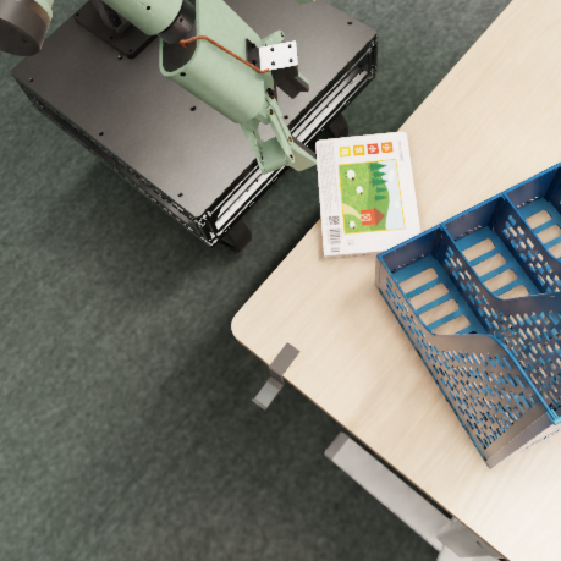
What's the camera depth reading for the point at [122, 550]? Approx. 1.40 m.
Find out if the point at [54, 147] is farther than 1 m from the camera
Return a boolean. True
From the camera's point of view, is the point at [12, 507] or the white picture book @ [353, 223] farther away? The point at [12, 507].
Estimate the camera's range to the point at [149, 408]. Approx. 1.51 m.
